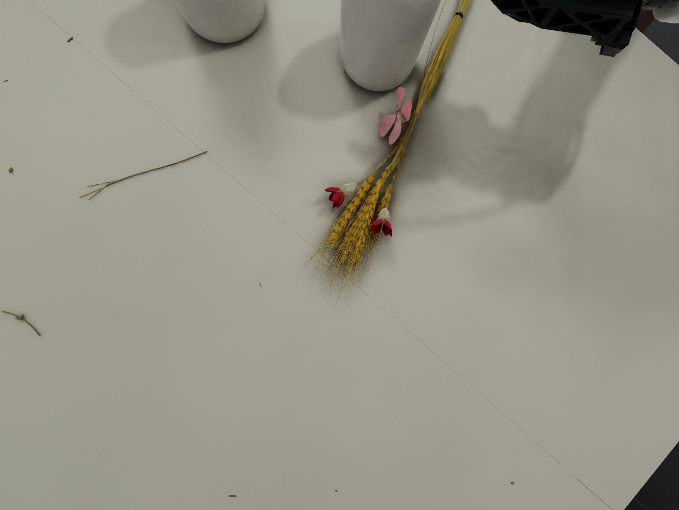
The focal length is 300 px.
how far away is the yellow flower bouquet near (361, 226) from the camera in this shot approx. 27.9 cm
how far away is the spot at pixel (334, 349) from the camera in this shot approx. 29.9 cm
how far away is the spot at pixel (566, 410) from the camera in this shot approx. 30.3 cm
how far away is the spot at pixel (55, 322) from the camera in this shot approx. 29.3 cm
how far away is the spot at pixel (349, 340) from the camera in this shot approx. 29.9 cm
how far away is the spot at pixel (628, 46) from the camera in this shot approx. 31.3 cm
